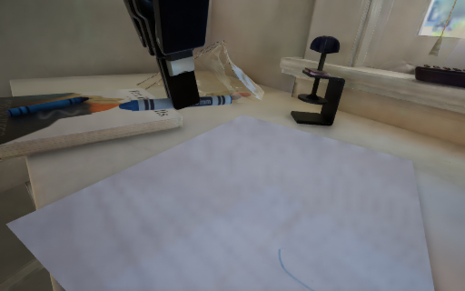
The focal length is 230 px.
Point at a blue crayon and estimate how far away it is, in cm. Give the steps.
Pixel: (157, 105)
Edge pixels: (119, 106), (171, 103)
Span in the image = √((171 − 119)² + (106 − 103)²) = 52 px
Physical span ≈ 3.7 cm
Distance = focal length × physical span ÷ span in the image = 230 × 3.7 ÷ 52 = 16.4 cm
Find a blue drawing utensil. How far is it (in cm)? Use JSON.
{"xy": [11, 111], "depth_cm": 24.4}
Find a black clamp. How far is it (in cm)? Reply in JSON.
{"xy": [329, 114], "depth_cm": 35.2}
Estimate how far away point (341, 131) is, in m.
0.331
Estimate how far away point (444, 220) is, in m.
0.176
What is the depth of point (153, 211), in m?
0.156
